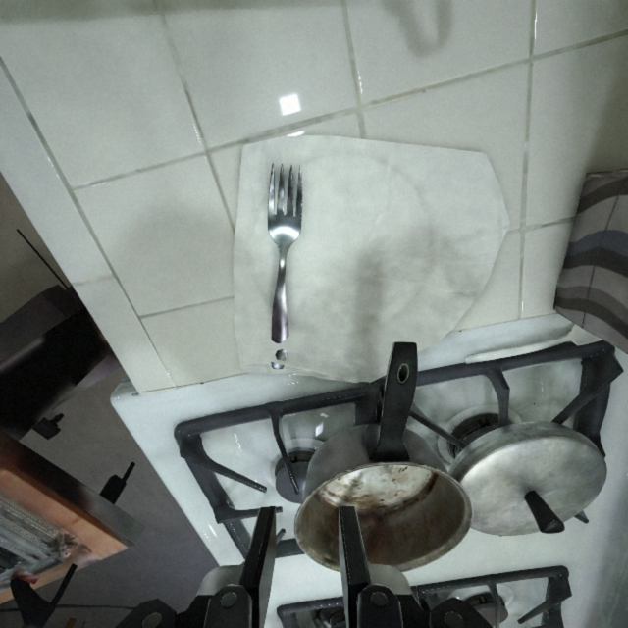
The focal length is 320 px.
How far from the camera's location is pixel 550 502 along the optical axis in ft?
1.076

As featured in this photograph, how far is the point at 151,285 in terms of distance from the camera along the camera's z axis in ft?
0.892

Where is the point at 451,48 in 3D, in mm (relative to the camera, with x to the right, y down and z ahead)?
(87, -168, 200)

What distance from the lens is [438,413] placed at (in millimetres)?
377

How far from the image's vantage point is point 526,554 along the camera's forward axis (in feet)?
1.525

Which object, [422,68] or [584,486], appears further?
[584,486]

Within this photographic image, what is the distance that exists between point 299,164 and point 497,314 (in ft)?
0.691

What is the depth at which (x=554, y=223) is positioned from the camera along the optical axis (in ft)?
0.808

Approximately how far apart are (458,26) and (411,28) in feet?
0.095

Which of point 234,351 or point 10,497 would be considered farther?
point 10,497

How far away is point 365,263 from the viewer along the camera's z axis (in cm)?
25.8

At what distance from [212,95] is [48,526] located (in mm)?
675

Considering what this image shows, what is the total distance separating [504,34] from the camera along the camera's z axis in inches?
7.75

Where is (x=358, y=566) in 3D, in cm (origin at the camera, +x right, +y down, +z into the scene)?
(1.4, 8.1, 10.1)

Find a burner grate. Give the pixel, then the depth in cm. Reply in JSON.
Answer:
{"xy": [369, 405], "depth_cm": 31.8}

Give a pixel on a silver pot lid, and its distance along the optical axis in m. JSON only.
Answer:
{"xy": [545, 475], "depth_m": 0.310}

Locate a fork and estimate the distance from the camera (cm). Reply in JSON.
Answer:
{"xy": [280, 225], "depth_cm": 24.5}

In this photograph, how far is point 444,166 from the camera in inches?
8.93

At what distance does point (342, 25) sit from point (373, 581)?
0.918ft

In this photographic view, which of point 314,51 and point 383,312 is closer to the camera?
point 314,51
